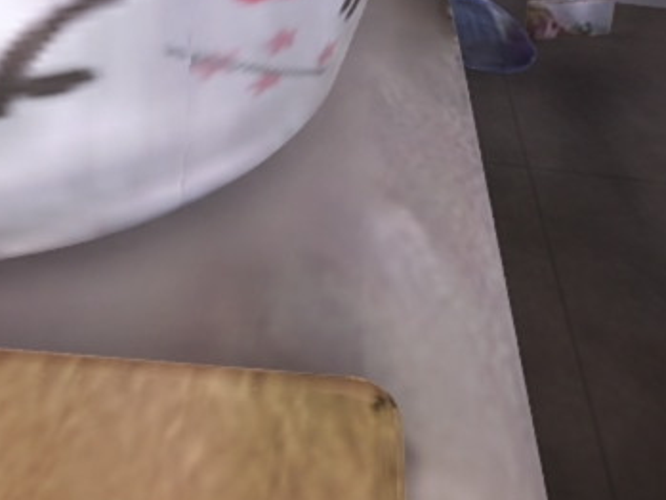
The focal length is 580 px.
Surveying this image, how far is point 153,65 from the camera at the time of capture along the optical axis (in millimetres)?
81

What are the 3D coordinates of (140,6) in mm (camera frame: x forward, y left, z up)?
(71, 25, 32)

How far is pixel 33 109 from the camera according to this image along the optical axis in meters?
0.077

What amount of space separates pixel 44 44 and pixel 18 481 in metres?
0.049

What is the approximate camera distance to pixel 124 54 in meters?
0.076

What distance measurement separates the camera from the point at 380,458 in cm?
6.7

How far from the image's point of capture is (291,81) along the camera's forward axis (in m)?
0.110

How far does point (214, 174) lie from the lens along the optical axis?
115mm

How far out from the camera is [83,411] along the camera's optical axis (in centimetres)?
6.8

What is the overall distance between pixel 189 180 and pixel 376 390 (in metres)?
0.059

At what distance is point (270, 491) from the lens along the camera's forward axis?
6.4cm

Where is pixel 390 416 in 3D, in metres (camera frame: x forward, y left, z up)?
(0.070, -0.007, -0.019)

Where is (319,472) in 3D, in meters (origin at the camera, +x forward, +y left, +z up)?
(0.065, 0.001, -0.023)

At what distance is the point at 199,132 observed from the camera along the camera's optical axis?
10.0 cm
